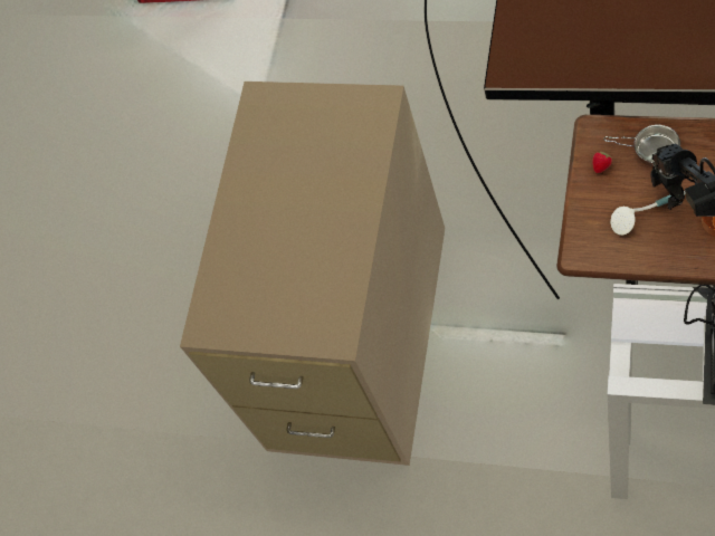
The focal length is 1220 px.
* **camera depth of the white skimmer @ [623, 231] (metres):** 2.5
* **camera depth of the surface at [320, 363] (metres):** 2.6
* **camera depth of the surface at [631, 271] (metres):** 2.5
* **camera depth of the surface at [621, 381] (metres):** 2.4
